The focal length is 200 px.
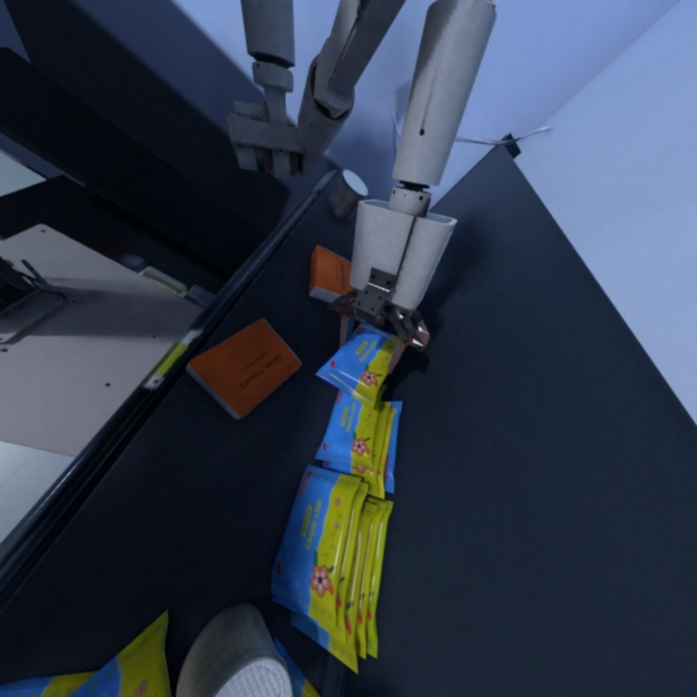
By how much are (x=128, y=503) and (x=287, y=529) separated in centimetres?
16.6

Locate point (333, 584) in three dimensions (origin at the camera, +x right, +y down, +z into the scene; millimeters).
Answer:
(-15, 242, 208)

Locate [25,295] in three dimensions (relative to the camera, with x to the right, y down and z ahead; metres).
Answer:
(-0.869, -0.143, 0.549)

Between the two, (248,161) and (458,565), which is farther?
(248,161)

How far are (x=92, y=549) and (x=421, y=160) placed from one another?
41.5 cm

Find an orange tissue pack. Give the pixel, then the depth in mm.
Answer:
[256,365], 269 mm

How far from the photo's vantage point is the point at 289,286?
387mm

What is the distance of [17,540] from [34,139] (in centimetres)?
108.9

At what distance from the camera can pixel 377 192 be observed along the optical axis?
716mm

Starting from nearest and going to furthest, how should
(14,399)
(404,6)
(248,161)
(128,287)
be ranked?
(248,161) < (404,6) < (14,399) < (128,287)

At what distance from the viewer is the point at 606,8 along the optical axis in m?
0.389

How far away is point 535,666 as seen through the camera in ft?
0.442

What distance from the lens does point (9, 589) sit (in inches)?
6.09

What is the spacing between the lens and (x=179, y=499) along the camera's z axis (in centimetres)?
21.5

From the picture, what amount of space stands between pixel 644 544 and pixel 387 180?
0.881m

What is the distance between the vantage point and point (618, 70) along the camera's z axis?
1.328ft

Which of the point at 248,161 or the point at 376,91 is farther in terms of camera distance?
the point at 376,91

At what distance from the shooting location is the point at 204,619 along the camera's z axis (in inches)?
7.79
